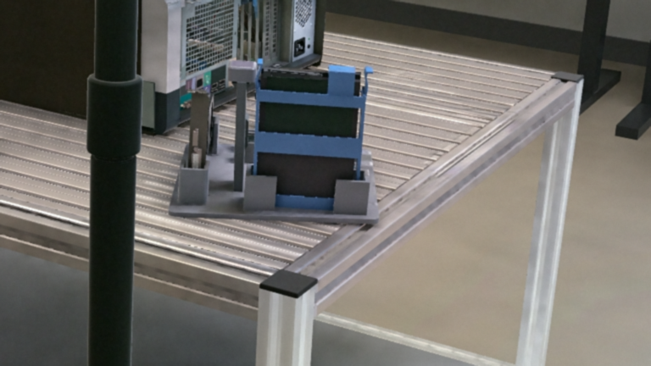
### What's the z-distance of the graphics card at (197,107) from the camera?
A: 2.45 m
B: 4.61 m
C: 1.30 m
C

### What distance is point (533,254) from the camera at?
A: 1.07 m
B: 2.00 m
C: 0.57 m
B

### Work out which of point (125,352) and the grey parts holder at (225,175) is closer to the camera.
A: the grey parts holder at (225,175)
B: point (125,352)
B

